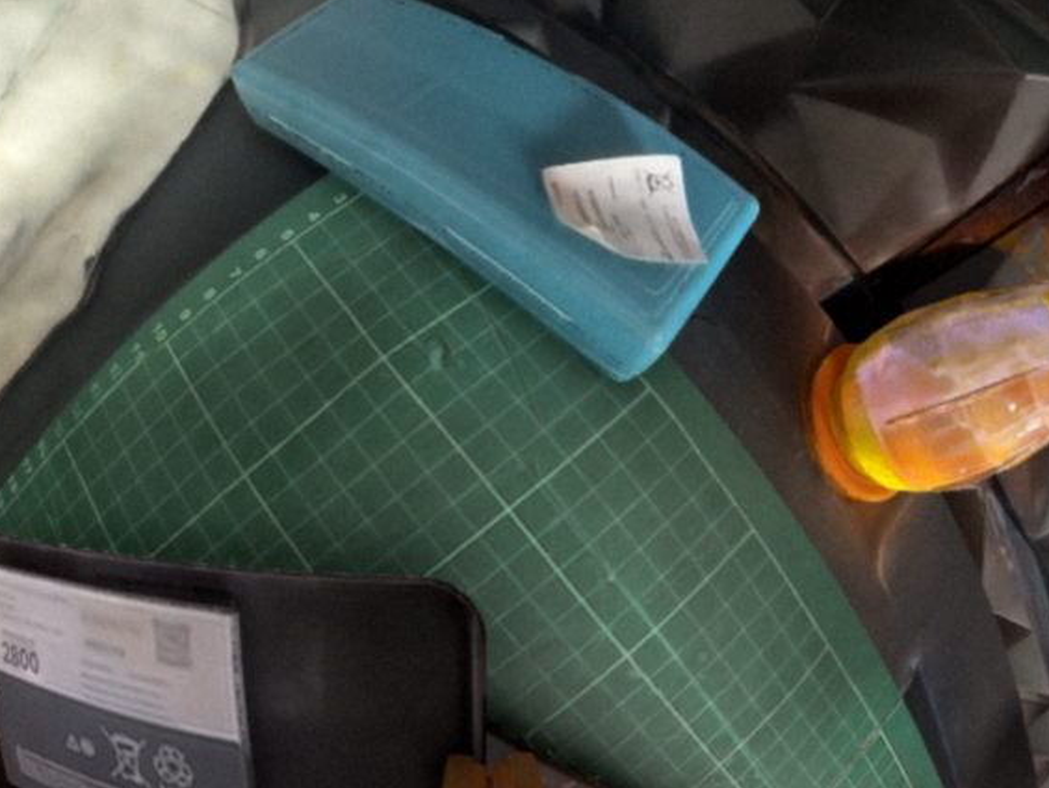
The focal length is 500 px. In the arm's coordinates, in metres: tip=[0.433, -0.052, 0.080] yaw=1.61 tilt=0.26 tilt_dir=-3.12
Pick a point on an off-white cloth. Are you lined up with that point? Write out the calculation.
Off-white cloth: pixel (78, 39)
Where the gripper would land: (481, 706)
Error right in the image ≈ -0.140 m
Error up in the image ≈ 0.202 m
Image right, in the arm's axes = (cos(yaw), sin(yaw)) = (cos(1.61), sin(1.61)) = (-0.039, 0.999)
Image up, in the arm's axes = (-sin(yaw), cos(yaw)) = (-0.999, -0.039)
Move = error right × image right + error up × image up = -0.140 × (-0.039, 0.999) + 0.202 × (-0.999, -0.039) = (-0.196, -0.148) m
Target = tip + move = (0.433, -0.052) + (-0.196, -0.148) = (0.237, -0.200) m
Distance to move = √((-0.196)² + (-0.148)²) = 0.246 m
Lined up (within 0.02 m)? 0.246 ≥ 0.02, so no
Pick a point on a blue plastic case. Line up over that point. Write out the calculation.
Blue plastic case: pixel (576, 240)
Where the gripper would land: (481, 706)
Error right in the image ≈ 0.021 m
Error up in the image ≈ 0.111 m
Image right, in the arm's axes = (cos(yaw), sin(yaw)) = (cos(1.61), sin(1.61)) = (-0.039, 0.999)
Image up, in the arm's axes = (-sin(yaw), cos(yaw)) = (-0.999, -0.039)
Move = error right × image right + error up × image up = 0.021 × (-0.039, 0.999) + 0.111 × (-0.999, -0.039) = (-0.112, 0.017) m
Target = tip + move = (0.433, -0.052) + (-0.112, 0.017) = (0.321, -0.035) m
Distance to move = √((-0.112)² + 0.017²) = 0.113 m
Lined up before moving (within 0.02 m)? 0.113 ≥ 0.02, so no
